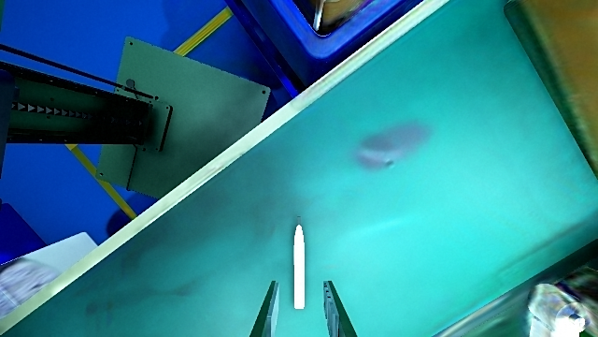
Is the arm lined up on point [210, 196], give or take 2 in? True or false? False.
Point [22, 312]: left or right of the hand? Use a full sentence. Relative to the end effector, point [22, 312] falls on the left.
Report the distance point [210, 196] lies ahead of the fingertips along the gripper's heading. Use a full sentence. The axial distance from the jaws to point [210, 196] is 13 mm.
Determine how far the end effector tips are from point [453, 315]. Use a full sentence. From the end effector fingertips to point [453, 315] it is 175 mm.
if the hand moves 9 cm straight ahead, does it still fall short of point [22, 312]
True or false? False.
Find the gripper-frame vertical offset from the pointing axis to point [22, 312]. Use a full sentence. For the arm to point straight at point [22, 312], its up/down shift in the tool frame is 40 mm down.
